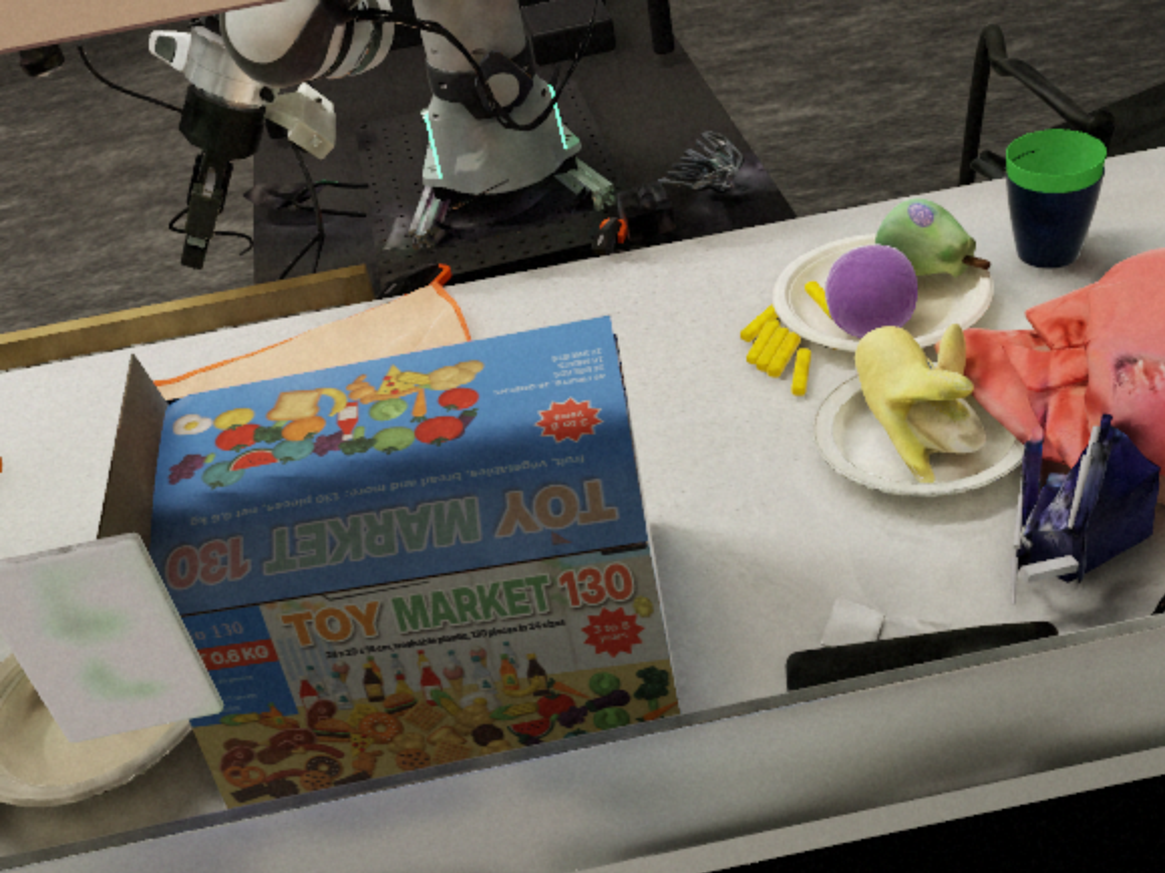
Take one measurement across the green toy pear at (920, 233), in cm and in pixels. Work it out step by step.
Real size ≈ 8.0 cm
Edge pixels: (890, 211), (965, 267)
Apparent size = √((965 − 890)² + (267 − 211)²) = 94 px
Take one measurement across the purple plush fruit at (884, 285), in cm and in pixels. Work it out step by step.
Real size ≈ 7.1 cm
Edge pixels: (827, 300), (915, 277)
Apparent size = √((915 − 827)² + (300 − 277)²) = 91 px
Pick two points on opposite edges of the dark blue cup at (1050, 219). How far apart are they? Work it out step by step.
Real size ≈ 6.5 cm
Edge pixels: (1010, 221), (1092, 217)
Apparent size = √((1092 − 1010)² + (221 − 217)²) = 82 px
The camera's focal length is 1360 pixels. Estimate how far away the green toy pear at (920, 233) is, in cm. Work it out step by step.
Distance from the camera = focal length × real size ÷ apparent size = 1360 × 8.0 ÷ 94 = 115.7 cm
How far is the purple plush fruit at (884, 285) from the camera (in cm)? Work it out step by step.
Distance from the camera = focal length × real size ÷ apparent size = 1360 × 7.1 ÷ 91 = 106.1 cm
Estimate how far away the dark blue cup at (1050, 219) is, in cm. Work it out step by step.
Distance from the camera = focal length × real size ÷ apparent size = 1360 × 6.5 ÷ 82 = 107.8 cm
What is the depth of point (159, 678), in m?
0.61
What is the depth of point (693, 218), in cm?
156.1
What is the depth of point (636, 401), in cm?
108.0
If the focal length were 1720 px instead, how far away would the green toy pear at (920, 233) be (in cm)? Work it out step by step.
Distance from the camera = focal length × real size ÷ apparent size = 1720 × 8.0 ÷ 94 = 146.4 cm
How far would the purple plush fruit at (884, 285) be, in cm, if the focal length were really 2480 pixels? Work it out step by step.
Distance from the camera = focal length × real size ÷ apparent size = 2480 × 7.1 ÷ 91 = 193.5 cm
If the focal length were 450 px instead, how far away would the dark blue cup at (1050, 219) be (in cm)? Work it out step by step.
Distance from the camera = focal length × real size ÷ apparent size = 450 × 6.5 ÷ 82 = 35.7 cm
